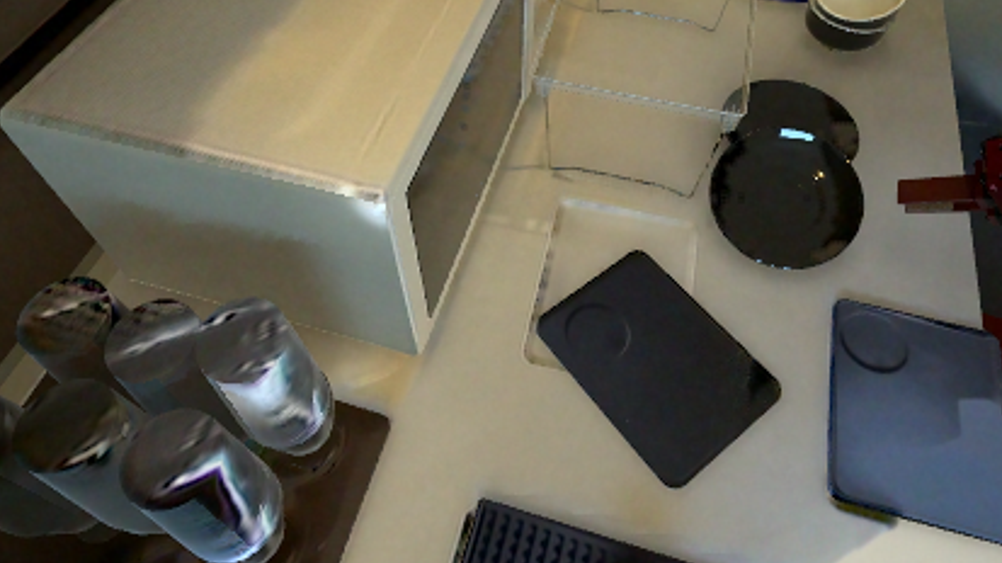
Going straight from the white microwave located at (399, 66) to the black saucer located at (792, 214) covers 17.6 inches.
In reality, the black saucer located at (792, 214) is 6.1 inches wide.
As for the tumbler located at (226, 513) and the black saucer located at (792, 214), the farther away is the black saucer.
The white microwave located at (399, 66) appears at a camera distance of 20.8 inches.
Measured point to point, the tumbler located at (226, 513) and the tray located at (959, 479) are 22.5 inches apart.
